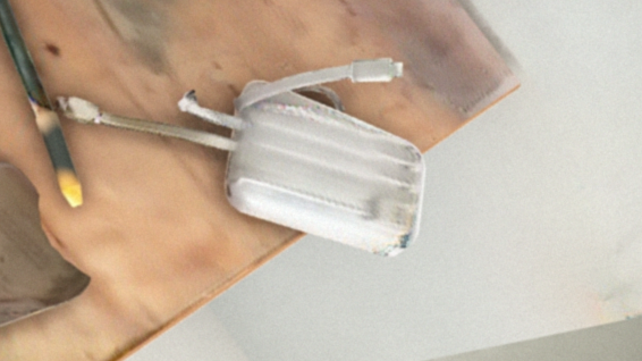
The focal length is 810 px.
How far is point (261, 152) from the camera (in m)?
0.384
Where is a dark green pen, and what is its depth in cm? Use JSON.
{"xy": [52, 137], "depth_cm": 36.6}
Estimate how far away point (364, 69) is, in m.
0.343
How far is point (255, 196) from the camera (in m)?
0.379
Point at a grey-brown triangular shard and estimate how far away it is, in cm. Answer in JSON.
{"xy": [9, 275], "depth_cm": 35.0}
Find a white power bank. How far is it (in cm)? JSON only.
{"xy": [275, 129], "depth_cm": 38.9}
